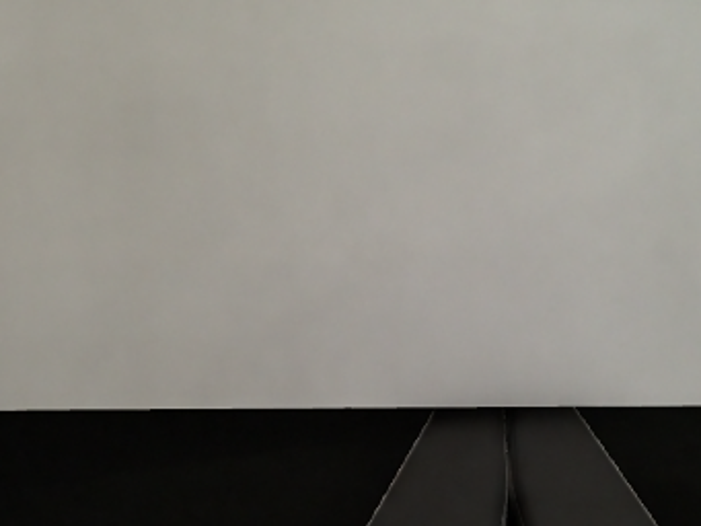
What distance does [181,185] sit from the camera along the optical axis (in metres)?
0.118

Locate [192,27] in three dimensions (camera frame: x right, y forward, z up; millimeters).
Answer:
(-12, 120, 18)

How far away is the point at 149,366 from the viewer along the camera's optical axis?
117 mm

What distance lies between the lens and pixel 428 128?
0.388 feet

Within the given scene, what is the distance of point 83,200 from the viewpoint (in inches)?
4.65

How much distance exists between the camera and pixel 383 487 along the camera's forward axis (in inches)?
6.79

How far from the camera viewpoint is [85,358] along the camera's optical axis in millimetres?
117

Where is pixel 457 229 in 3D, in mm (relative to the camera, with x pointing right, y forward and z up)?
(8, 117, 3)

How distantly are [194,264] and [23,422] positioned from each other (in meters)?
0.060

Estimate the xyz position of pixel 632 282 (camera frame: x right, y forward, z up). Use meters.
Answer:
(0.021, 0.116, -0.001)

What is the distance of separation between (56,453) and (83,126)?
0.062 m

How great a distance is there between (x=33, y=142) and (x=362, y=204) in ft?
0.082

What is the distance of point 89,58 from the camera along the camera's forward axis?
12.0cm

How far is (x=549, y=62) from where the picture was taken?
0.119 metres

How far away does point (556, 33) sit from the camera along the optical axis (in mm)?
119

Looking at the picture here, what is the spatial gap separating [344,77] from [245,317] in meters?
0.020
